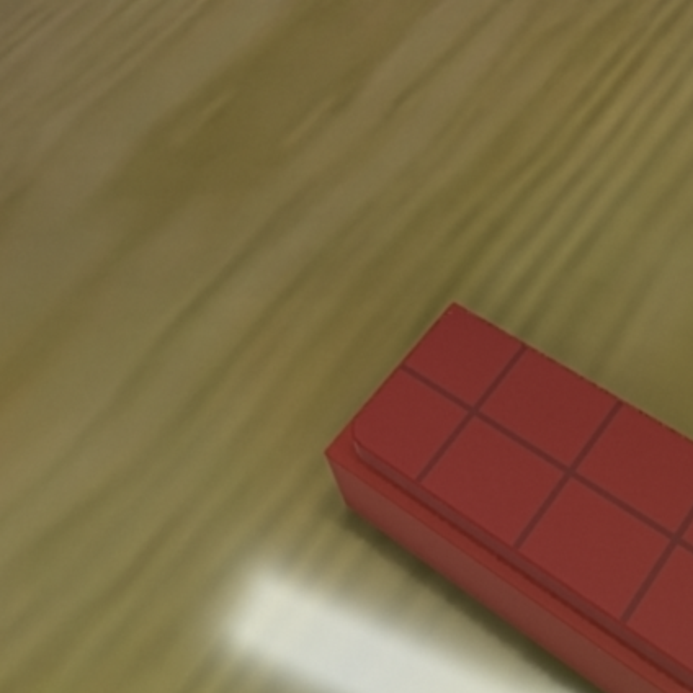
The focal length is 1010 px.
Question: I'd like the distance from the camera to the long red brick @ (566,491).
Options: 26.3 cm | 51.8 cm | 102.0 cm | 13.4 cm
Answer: 13.4 cm

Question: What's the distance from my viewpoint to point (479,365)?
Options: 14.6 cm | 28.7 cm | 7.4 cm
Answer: 14.6 cm

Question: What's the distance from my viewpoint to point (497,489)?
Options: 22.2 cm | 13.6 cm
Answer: 13.6 cm

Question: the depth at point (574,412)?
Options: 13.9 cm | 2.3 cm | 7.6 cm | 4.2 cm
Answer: 13.9 cm

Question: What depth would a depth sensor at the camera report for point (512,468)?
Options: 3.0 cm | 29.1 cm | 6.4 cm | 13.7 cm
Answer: 13.7 cm

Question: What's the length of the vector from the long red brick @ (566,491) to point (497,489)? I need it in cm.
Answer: 0.9 cm.

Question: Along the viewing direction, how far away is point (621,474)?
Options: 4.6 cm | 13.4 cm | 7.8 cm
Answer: 13.4 cm

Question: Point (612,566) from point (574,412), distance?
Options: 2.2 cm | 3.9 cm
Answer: 2.2 cm

